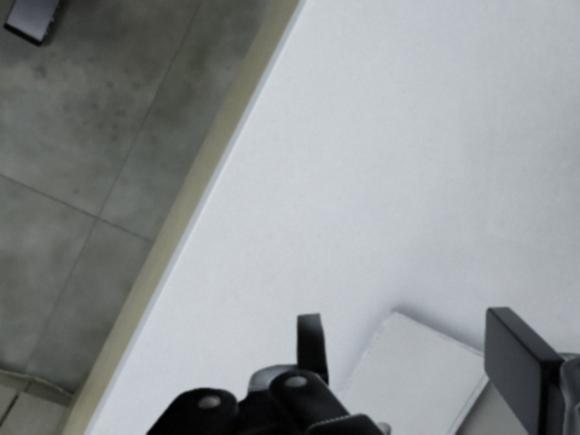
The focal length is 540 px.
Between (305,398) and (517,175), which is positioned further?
(517,175)

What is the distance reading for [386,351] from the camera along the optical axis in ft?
1.241

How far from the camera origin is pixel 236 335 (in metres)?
0.384

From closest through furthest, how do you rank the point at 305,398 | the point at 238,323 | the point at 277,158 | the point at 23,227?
1. the point at 305,398
2. the point at 277,158
3. the point at 238,323
4. the point at 23,227

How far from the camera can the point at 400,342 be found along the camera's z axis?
0.378m

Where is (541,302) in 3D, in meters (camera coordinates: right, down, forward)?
(0.195, 0.066, 0.415)

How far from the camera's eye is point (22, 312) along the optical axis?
4.014 ft

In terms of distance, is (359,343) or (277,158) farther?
(359,343)

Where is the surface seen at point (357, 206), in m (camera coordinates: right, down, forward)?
(0.046, -0.008, 0.374)

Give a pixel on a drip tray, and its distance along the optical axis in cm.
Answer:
(341, 393), 38.5 cm

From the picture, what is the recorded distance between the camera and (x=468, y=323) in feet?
1.345

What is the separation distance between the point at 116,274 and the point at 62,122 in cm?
35.1

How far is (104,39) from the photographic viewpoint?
1110 mm

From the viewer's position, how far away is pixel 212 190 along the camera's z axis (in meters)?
0.358

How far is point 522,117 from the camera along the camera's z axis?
1.233ft

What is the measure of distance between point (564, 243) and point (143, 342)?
31.7cm

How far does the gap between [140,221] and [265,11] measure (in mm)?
529

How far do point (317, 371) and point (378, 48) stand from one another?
0.273m
